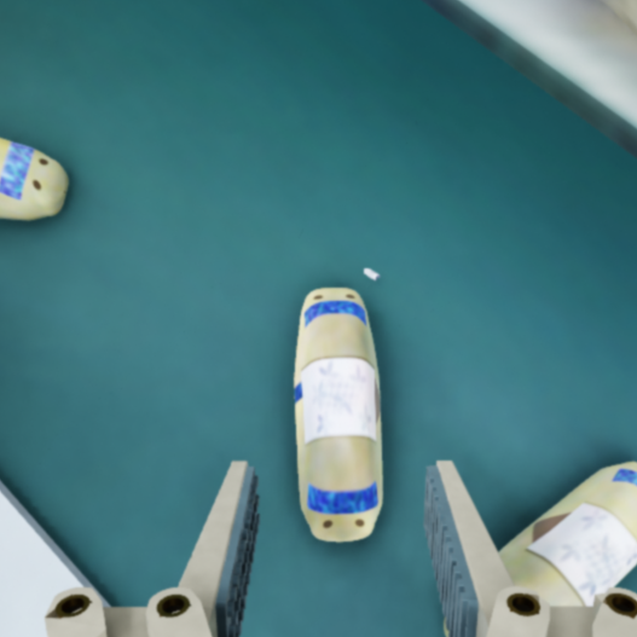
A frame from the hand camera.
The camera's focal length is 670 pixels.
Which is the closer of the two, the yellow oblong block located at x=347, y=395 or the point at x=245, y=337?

yellow oblong block located at x=347, y=395

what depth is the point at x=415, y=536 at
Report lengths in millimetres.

236

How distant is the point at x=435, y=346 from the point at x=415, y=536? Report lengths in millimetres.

72

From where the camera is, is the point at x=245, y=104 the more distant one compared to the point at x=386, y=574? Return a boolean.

true

